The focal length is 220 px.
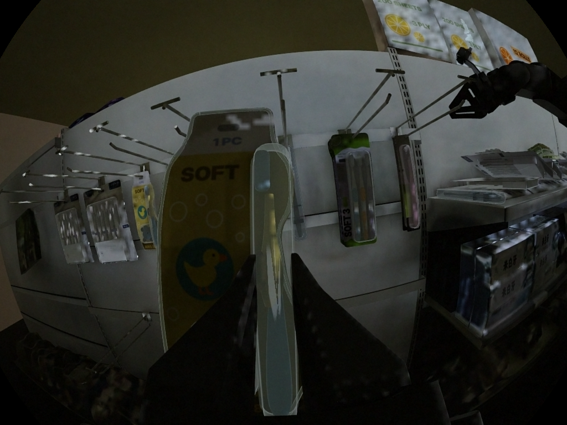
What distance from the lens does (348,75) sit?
49.7cm

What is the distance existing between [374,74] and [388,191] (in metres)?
0.329

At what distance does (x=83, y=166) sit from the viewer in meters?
0.532

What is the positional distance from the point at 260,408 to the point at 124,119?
0.745 metres

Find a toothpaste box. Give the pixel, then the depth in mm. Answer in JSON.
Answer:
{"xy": [469, 246], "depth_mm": 373}

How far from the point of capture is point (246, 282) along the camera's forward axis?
0.080 m

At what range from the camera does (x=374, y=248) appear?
54.9cm

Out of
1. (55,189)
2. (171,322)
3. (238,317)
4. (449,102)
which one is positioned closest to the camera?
(238,317)

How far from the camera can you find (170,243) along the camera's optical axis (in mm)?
118

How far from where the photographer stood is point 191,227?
0.121 m

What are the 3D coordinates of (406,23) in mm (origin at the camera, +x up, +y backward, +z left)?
(619, -458, -403)

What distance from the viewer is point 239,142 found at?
132 millimetres

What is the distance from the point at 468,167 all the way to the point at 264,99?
64.4 centimetres

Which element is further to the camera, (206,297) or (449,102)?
(449,102)

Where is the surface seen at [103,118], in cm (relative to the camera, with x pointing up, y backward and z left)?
(30.8, -51.4, 59.1)

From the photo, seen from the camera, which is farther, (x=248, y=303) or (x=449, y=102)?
(x=449, y=102)

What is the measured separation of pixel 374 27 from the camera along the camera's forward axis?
0.515 metres

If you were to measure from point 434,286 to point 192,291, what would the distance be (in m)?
0.644
